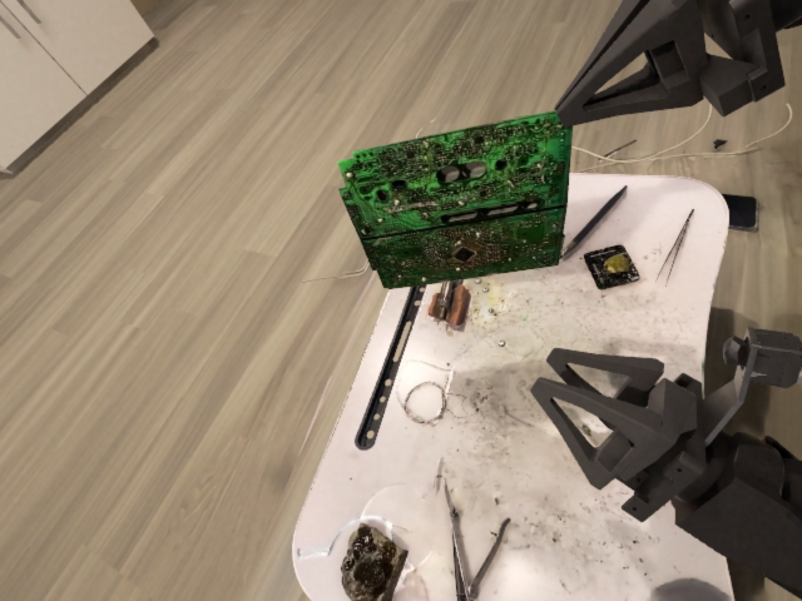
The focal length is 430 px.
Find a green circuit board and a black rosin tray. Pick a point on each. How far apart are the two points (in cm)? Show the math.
Green circuit board: at (481, 192), depth ≈ 34.5 cm
Black rosin tray: at (615, 267), depth ≈ 51.7 cm
Difference across the image ≈ 19.7 cm
Depth difference = 51.7 - 34.5 = 17.2 cm
Total distance = √(difference across the image² + depth difference²) = √(19.7² + 17.2²) = 26.2 cm
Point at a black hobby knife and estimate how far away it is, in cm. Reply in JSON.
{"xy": [603, 213], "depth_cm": 56.6}
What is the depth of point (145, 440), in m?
0.870
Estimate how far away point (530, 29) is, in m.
1.311
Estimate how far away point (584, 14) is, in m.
1.280
